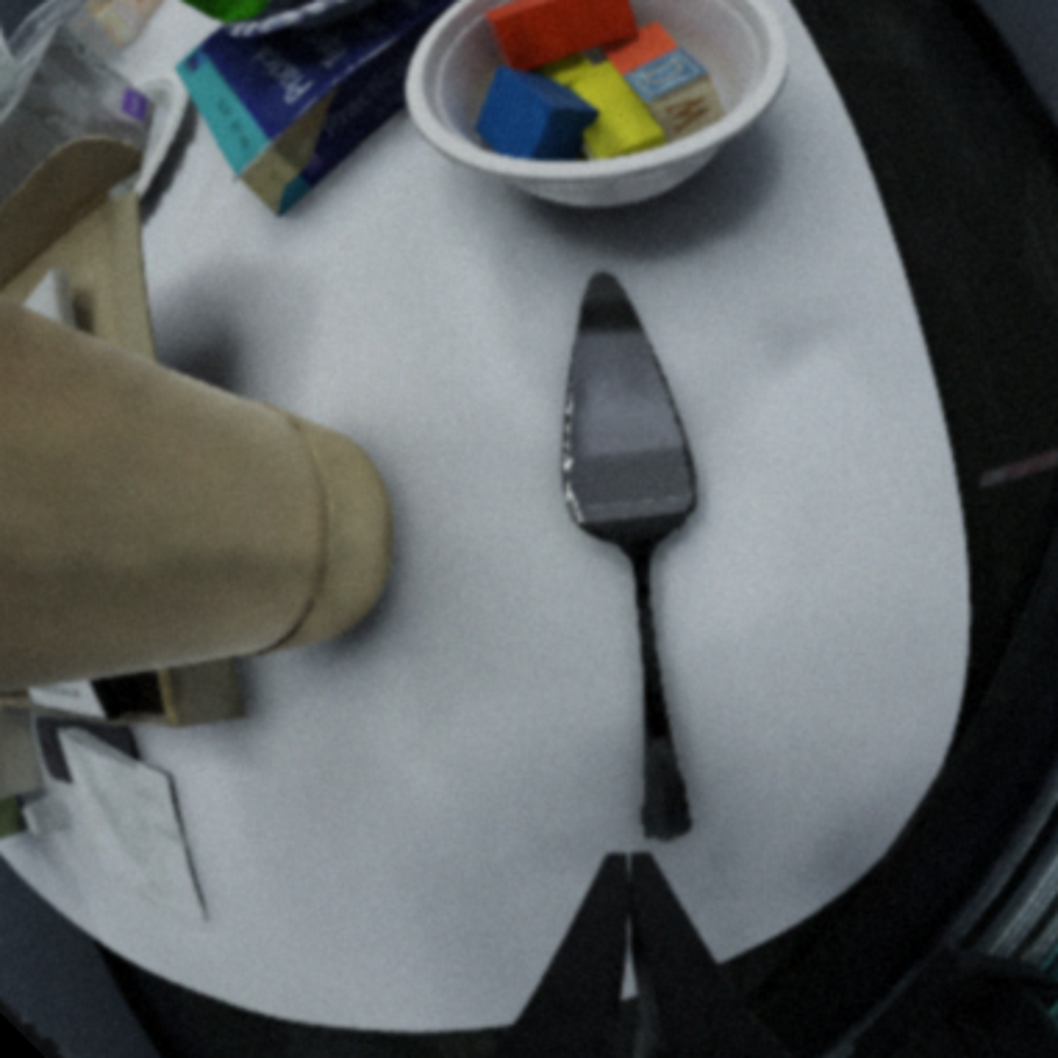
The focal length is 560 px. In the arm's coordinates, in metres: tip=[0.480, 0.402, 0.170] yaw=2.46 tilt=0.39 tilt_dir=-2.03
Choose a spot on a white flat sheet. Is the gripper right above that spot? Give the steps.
White flat sheet: at (134, 823)
Where the gripper would land: (645, 725)
Offset right in the picture: about -0.294 m
Offset up in the picture: about -0.112 m
Picture right, in the arm's axes = (cos(yaw), sin(yaw)) = (cos(2.46), sin(2.46)) = (-0.777, 0.630)
Picture up, in the arm's axes = (-sin(yaw), cos(yaw)) = (-0.630, -0.777)
Move = offset right * picture right + offset up * picture up = -0.294 * (-0.777, 0.630) + (-0.112) * (-0.630, -0.777) = (0.299, -0.098) m
New position = tip + move = (0.480, 0.402) + (0.299, -0.098) = (0.779, 0.304) m
Distance to move = sqrt(0.299^2 + (-0.098)^2) = 0.315 m
Lined up (within 0.02 m)? 0.315 >= 0.02, so no
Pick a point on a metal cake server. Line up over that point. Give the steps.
Metal cake server: at (612, 409)
Where the gripper would land: (645, 725)
Offset right in the picture: about -0.011 m
Offset up in the picture: about 0.116 m
Picture right, in the arm's axes = (cos(yaw), sin(yaw)) = (cos(2.46), sin(2.46)) = (-0.777, 0.630)
Picture up, in the arm's axes = (-sin(yaw), cos(yaw)) = (-0.630, -0.777)
Move = offset right * picture right + offset up * picture up = -0.011 * (-0.777, 0.630) + 0.116 * (-0.630, -0.777) = (-0.065, -0.097) m
New position = tip + move = (0.480, 0.402) + (-0.065, -0.097) = (0.415, 0.305) m
Distance to move = sqrt((-0.065)^2 + (-0.097)^2) = 0.117 m
Already lined up (within 0.02 m)? 0.117 >= 0.02, so no
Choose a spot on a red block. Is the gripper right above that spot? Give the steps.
Red block: at (601, 12)
Where the gripper would land: (645, 725)
Offset right in the picture: about -0.013 m
Offset up in the picture: about 0.287 m
Picture right, in the arm's axes = (cos(yaw), sin(yaw)) = (cos(2.46), sin(2.46)) = (-0.777, 0.630)
Picture up, in the arm's axes = (-sin(yaw), cos(yaw)) = (-0.630, -0.777)
Move = offset right * picture right + offset up * picture up = -0.013 * (-0.777, 0.630) + 0.287 * (-0.630, -0.777) = (-0.171, -0.231) m
New position = tip + move = (0.480, 0.402) + (-0.171, -0.231) = (0.309, 0.171) m
Distance to move = sqrt((-0.171)^2 + (-0.231)^2) = 0.287 m
Lined up (within 0.02 m)? 0.287 >= 0.02, so no
